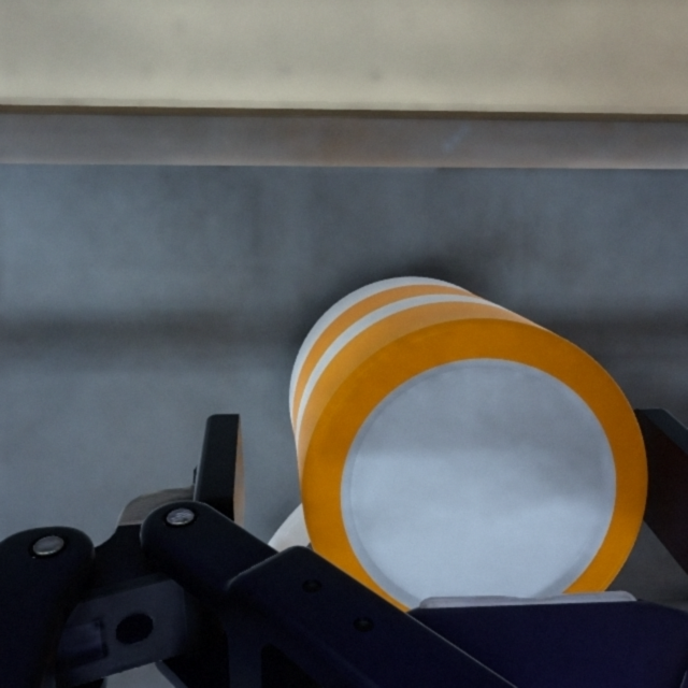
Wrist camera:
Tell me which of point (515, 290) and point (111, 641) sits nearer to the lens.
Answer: It looks like point (111, 641) is nearer.
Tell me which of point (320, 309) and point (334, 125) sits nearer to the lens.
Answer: It looks like point (334, 125) is nearer.
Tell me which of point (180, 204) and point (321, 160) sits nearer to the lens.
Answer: It looks like point (321, 160) is nearer.
